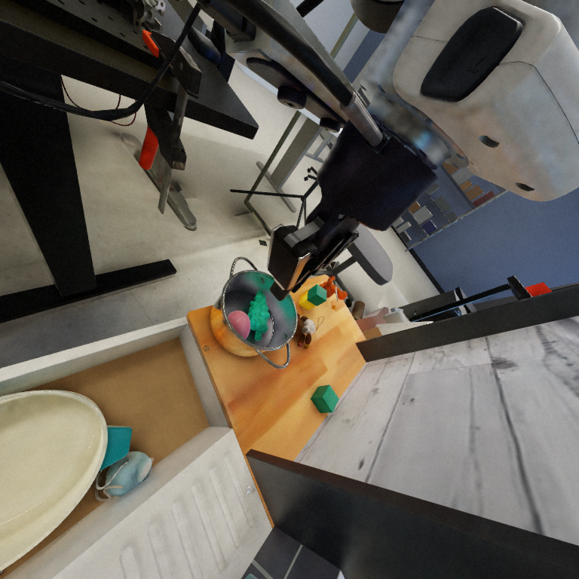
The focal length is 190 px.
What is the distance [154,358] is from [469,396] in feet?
1.38

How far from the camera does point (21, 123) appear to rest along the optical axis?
0.856ft

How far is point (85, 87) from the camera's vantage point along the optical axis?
3.429 feet

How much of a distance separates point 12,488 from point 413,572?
1.136 ft

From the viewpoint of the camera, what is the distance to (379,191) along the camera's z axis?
0.397 ft

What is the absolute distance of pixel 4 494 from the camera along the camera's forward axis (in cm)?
17.7

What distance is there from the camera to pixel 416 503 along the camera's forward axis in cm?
10.7

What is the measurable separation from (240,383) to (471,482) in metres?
0.24

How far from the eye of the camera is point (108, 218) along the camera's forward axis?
80.6cm

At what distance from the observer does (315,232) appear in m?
0.14

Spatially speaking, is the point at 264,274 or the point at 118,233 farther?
the point at 118,233

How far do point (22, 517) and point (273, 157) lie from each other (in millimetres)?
1486

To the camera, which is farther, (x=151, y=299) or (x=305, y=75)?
(x=151, y=299)

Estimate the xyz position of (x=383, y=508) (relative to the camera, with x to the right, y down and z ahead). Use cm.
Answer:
(5.7, 13.4, 11.5)

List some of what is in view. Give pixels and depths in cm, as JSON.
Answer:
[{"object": "light blue toy", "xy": [136, 467], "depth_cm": 21.7}]

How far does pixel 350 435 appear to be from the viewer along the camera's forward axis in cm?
25.4

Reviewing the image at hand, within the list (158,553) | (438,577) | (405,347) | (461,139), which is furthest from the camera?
(405,347)

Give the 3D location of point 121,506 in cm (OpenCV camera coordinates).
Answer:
(-16.5, 21.3, 18.5)
